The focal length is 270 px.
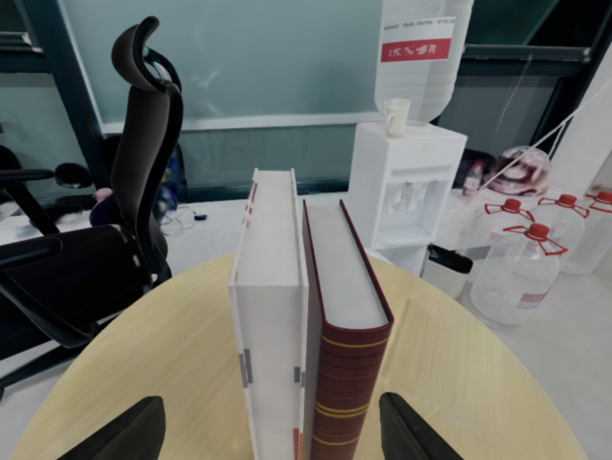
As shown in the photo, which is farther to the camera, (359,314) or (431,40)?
(431,40)

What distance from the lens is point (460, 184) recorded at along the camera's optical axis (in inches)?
64.37

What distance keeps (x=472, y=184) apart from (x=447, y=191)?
0.711 meters

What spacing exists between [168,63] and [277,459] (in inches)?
37.76

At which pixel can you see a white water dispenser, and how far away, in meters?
(412, 50), 0.801 meters

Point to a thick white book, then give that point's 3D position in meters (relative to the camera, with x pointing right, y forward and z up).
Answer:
(272,414), at (-0.025, 0.202, -0.133)

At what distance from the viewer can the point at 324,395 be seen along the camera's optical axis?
190mm

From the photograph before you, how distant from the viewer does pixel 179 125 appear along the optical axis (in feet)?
2.239

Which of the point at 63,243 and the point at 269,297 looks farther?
the point at 63,243

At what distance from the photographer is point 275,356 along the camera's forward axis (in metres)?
0.166

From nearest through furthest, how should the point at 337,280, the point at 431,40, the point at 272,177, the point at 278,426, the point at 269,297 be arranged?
1. the point at 269,297
2. the point at 337,280
3. the point at 278,426
4. the point at 272,177
5. the point at 431,40

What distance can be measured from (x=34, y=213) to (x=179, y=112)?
766 millimetres

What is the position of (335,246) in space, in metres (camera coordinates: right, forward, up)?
(0.024, 0.223, -0.012)

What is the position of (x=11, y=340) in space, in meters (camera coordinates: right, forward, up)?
(-0.727, 0.648, -0.268)

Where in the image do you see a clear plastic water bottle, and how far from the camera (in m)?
(517,265), 1.160 m

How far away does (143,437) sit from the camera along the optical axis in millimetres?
70

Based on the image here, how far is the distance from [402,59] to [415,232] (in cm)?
67.2

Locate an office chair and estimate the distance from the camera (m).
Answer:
(36,287), 0.765 m

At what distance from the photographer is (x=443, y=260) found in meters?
1.410

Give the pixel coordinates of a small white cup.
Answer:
(393, 113)

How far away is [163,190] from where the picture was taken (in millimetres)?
1298

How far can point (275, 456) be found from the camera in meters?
0.238
